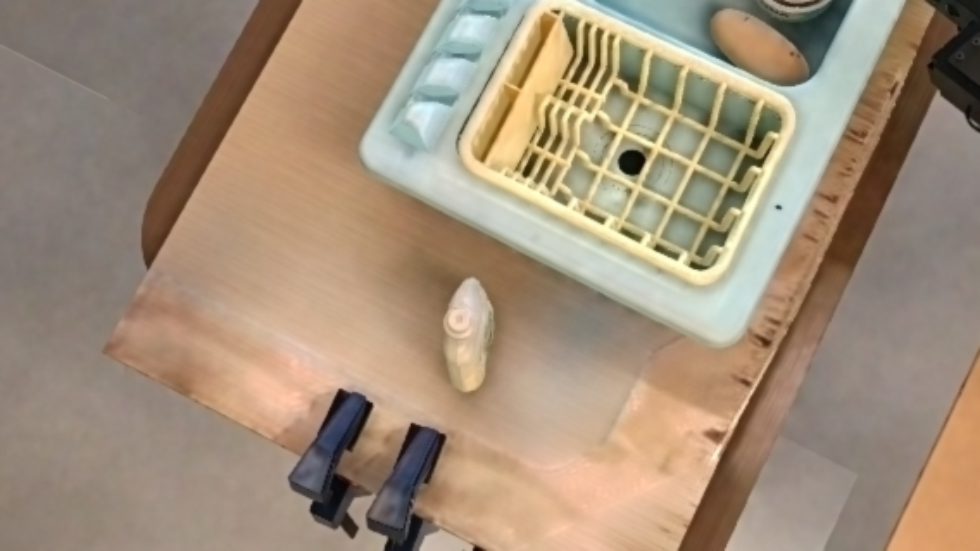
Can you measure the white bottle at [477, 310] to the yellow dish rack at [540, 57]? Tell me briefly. It comes to 0.16 metres.
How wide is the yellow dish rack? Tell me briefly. Looks like 0.18 metres.
